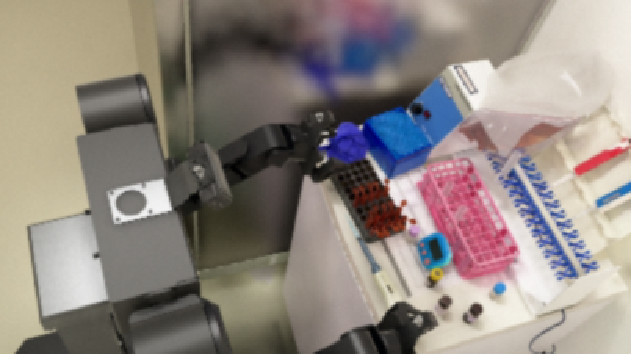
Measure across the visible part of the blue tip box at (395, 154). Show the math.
Physical size ≈ 13.1 cm
Opposite edges: (369, 143), (422, 165)
Size in the image = sqrt((422 - 369)^2 + (165 - 143)^2) = 57 px
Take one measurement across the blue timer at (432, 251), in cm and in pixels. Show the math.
Physical size ≈ 6.6 cm
Opposite edges: (419, 256), (450, 245)
Size in the image = sqrt((450 - 419)^2 + (256 - 245)^2) = 33 px
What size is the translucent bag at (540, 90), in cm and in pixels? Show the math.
Physical size ≈ 29.7 cm
Opposite edges: (480, 121), (604, 59)
Size in the image = sqrt((604 - 480)^2 + (121 - 59)^2) = 139 px
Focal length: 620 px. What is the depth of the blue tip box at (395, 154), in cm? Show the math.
Depth = focal length * physical size / size in the image = 620 * 13.1 / 57 = 142.5 cm
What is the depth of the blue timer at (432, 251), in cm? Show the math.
Depth = focal length * physical size / size in the image = 620 * 6.6 / 33 = 124.0 cm
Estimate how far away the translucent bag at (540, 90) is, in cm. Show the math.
Depth = focal length * physical size / size in the image = 620 * 29.7 / 139 = 132.5 cm
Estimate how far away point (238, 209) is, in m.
1.743
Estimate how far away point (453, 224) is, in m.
1.273
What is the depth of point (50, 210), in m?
2.266
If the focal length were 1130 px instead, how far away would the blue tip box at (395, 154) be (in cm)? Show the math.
Depth = focal length * physical size / size in the image = 1130 * 13.1 / 57 = 259.7 cm
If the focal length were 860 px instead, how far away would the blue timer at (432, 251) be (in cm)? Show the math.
Depth = focal length * physical size / size in the image = 860 * 6.6 / 33 = 172.0 cm
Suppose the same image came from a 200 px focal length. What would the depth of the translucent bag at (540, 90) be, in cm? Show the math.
Depth = focal length * physical size / size in the image = 200 * 29.7 / 139 = 42.7 cm
